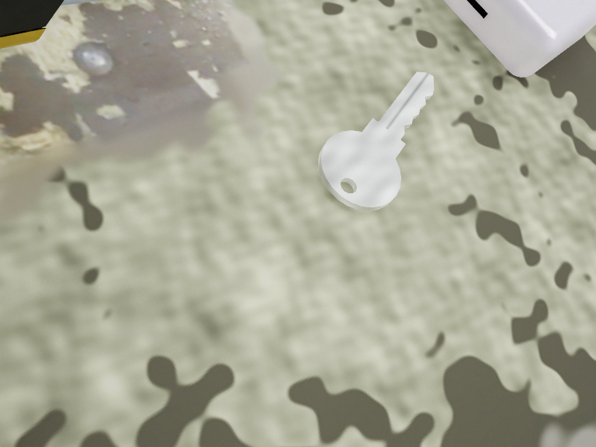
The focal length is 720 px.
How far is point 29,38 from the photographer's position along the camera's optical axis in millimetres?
154

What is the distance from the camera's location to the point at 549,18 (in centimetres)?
23.4

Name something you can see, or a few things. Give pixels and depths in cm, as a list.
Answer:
- silver key (377,143): 20.9 cm

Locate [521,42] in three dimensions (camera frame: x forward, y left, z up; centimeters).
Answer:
(23.6, -7.3, 6.0)

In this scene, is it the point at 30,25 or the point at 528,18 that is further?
the point at 528,18

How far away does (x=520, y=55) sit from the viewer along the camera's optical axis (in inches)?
9.41

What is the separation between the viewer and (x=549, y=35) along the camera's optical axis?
0.760 feet

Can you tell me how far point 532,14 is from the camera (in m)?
0.233

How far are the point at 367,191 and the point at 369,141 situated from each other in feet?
0.056

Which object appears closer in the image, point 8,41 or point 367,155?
point 8,41

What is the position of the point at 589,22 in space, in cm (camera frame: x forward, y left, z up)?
(24.6, -10.0, 6.9)

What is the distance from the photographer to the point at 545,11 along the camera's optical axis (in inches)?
9.26

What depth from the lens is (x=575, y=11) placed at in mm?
241

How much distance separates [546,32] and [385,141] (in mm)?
69

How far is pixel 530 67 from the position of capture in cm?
24.0

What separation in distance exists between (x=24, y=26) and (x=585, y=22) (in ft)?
0.600

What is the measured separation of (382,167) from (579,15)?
9.5 centimetres
